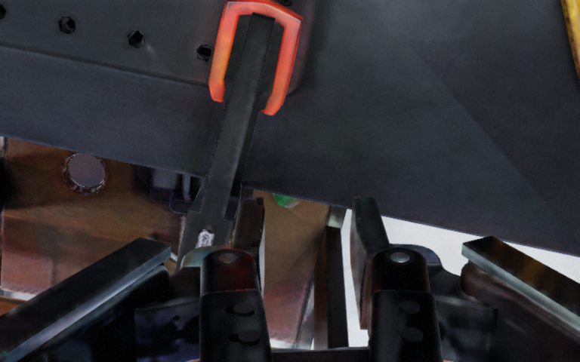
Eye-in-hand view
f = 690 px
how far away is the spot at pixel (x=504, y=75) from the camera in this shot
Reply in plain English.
About 26.2 centimeters from the camera.
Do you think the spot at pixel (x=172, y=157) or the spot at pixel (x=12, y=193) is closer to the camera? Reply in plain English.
The spot at pixel (x=172, y=157) is closer to the camera.
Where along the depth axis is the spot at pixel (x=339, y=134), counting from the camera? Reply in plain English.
Estimated at 27.3 centimeters.
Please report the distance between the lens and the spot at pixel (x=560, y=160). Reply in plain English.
About 27.4 centimeters.
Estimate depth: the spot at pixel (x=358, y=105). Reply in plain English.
The camera is 26.8 centimeters from the spot at pixel (x=358, y=105).
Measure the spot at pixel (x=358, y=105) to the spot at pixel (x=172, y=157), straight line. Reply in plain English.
Approximately 7.7 centimeters.
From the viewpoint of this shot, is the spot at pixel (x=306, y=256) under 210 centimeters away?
yes
